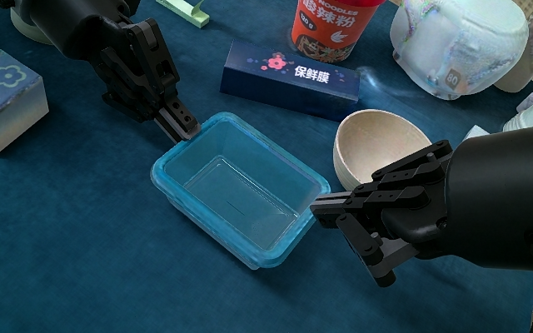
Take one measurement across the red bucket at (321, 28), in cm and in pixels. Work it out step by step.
Physical size ≈ 9.2 cm
Edge pixels: (293, 27), (360, 34)
Size in pixels = sqrt((360 - 293)^2 + (34 - 27)^2) = 67 px
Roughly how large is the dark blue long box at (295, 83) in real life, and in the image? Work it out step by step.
Physical size ≈ 16.1 cm
Edge pixels: (224, 65), (358, 99)
Size in pixels = sqrt((358 - 224)^2 + (99 - 65)^2) = 138 px
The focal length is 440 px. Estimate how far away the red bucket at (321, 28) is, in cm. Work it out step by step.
Distance = focal length * physical size / size in pixels = 440 * 9.2 / 67 = 60.4 cm
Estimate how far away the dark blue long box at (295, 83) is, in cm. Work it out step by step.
Distance = focal length * physical size / size in pixels = 440 * 16.1 / 138 = 51.3 cm
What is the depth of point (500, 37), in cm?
52.7
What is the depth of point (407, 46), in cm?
60.7
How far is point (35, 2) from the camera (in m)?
0.372
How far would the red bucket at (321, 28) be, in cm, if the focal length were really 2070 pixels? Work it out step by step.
Distance = focal length * physical size / size in pixels = 2070 * 9.2 / 67 = 284.2 cm
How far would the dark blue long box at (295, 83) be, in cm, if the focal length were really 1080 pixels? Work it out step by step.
Distance = focal length * physical size / size in pixels = 1080 * 16.1 / 138 = 126.0 cm
